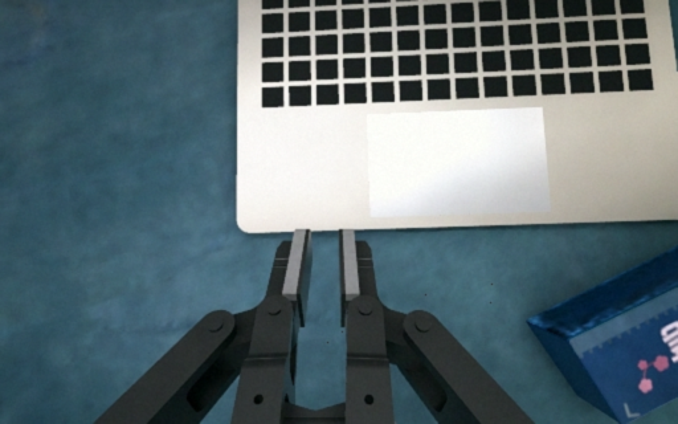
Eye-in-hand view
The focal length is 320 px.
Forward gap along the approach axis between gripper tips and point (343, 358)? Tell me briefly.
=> Roughly 0.005m.
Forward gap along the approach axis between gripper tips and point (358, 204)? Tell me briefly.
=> Roughly 0.073m.
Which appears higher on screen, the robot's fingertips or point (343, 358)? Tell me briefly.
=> In the image, the robot's fingertips appear higher than point (343, 358).
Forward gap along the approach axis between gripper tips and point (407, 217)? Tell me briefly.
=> Roughly 0.065m.
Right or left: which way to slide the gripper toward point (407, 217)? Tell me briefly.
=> Should be right.
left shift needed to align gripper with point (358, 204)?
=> no
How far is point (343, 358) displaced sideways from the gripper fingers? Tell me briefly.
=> 0.010m right.
